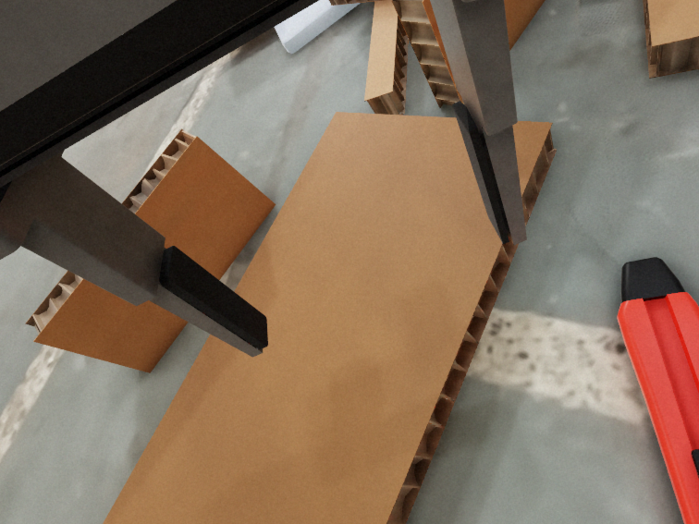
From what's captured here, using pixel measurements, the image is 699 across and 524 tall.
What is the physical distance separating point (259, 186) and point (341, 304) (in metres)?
0.191

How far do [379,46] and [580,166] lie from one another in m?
0.210

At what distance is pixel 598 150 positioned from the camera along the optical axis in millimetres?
267

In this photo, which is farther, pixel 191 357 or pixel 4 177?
pixel 191 357

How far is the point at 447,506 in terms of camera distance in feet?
0.731

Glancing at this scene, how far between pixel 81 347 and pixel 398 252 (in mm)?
245

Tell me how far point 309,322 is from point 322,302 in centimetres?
1.6

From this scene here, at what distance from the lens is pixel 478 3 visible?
0.071 metres

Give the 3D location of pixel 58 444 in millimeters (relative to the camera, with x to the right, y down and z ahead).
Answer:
(-254, 160, 398)

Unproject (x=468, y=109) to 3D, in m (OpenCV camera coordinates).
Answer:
(0.028, -0.036, 0.102)

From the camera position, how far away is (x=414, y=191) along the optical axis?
291 millimetres

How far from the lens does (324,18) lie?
47.8cm

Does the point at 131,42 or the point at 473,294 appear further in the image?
the point at 473,294

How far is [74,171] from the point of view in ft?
0.344

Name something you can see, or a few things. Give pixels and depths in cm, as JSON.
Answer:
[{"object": "red utility knife", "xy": [679, 346], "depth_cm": 19.3}]

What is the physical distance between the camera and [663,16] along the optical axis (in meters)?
0.257

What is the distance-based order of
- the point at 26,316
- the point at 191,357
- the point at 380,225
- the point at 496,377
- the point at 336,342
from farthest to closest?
the point at 26,316, the point at 191,357, the point at 380,225, the point at 336,342, the point at 496,377

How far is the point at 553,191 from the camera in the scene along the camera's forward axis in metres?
0.270
